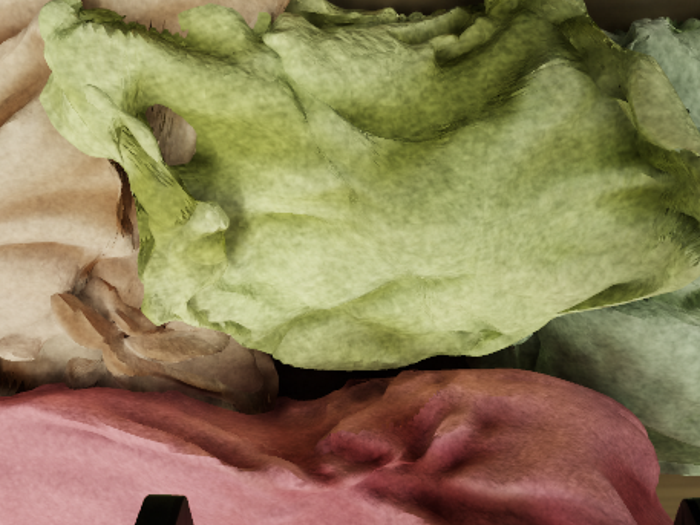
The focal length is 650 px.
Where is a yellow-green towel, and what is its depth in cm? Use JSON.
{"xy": [325, 135], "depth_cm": 18.0}
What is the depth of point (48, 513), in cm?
21.7
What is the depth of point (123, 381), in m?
0.218
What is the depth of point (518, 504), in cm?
19.4
